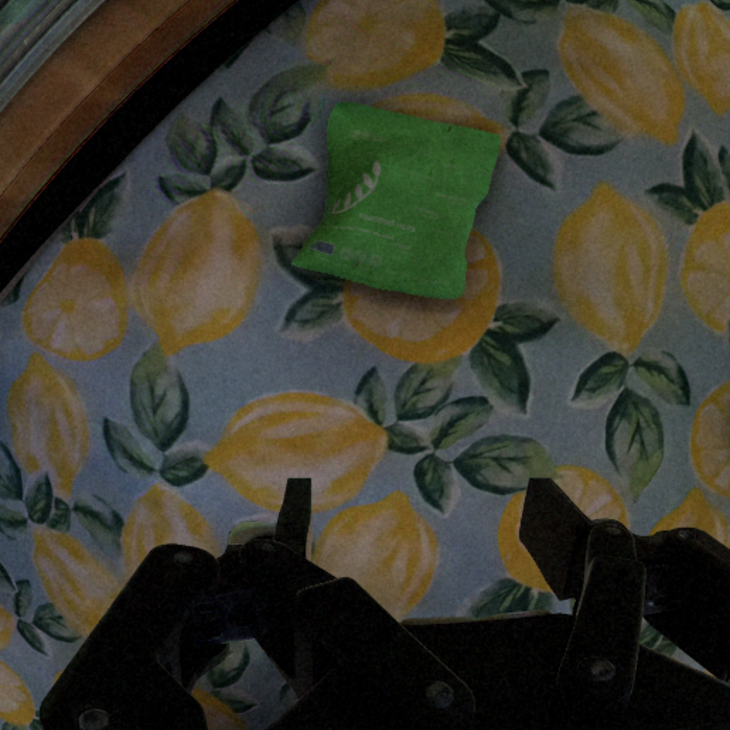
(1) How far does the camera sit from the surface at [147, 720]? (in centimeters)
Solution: about 6.3 centimeters
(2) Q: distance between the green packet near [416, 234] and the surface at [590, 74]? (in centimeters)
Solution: about 13.9 centimeters
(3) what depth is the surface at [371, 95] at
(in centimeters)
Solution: about 26.3 centimeters
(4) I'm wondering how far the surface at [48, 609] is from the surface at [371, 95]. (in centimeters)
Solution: about 38.6 centimeters
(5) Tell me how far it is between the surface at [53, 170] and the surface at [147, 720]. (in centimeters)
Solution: about 26.6 centimeters
